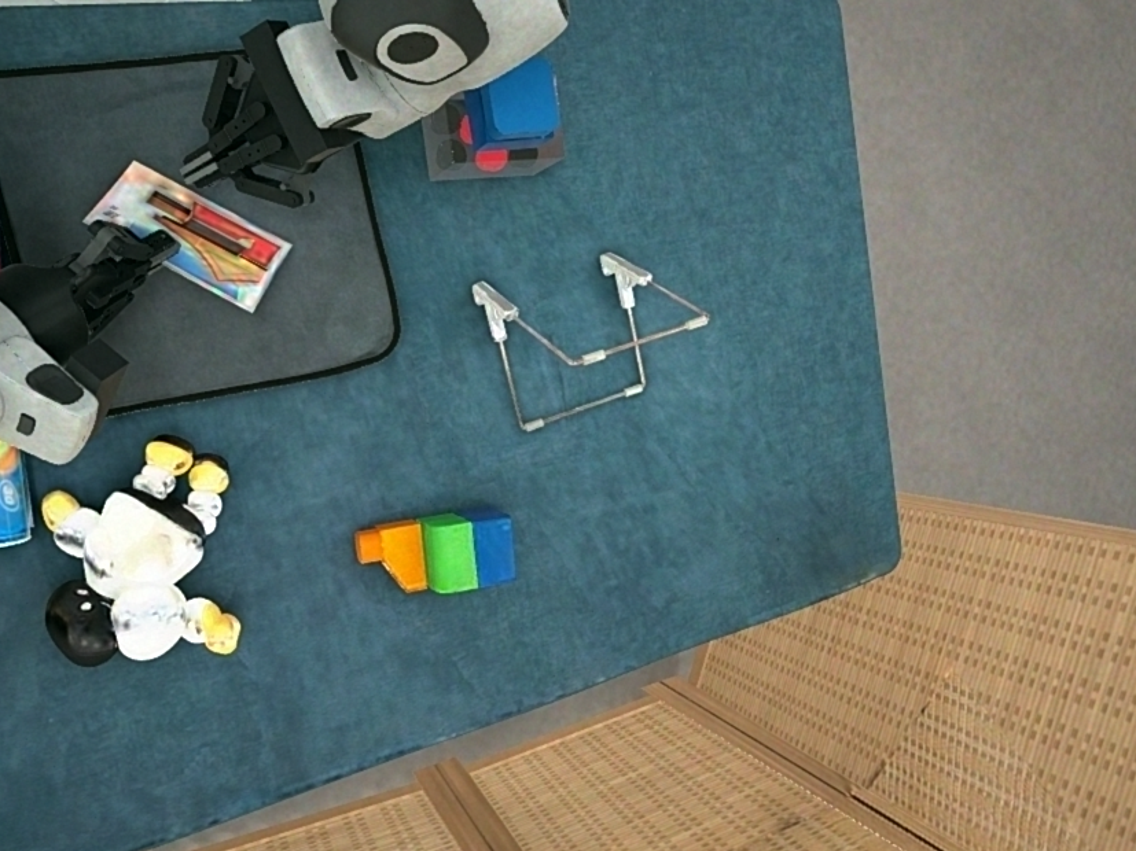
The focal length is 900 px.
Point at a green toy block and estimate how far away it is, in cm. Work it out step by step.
Position in the image: (438, 530)
Opposite edges: (442, 514), (455, 591)
Span in pixels = sqrt((455 - 442)^2 + (591 - 514)^2) = 78 px
Actual span: about 7.7 cm
Distance = focal length * actual span / span in pixels = 900 * 7.7 / 78 = 88.8 cm
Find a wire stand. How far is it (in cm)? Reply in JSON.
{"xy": [632, 273], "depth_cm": 88.8}
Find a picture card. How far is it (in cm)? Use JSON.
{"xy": [236, 242], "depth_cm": 77.0}
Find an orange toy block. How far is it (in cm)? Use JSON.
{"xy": [400, 546], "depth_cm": 83.4}
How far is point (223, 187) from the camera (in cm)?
78.0
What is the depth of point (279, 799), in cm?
83.8
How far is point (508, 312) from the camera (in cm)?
82.8
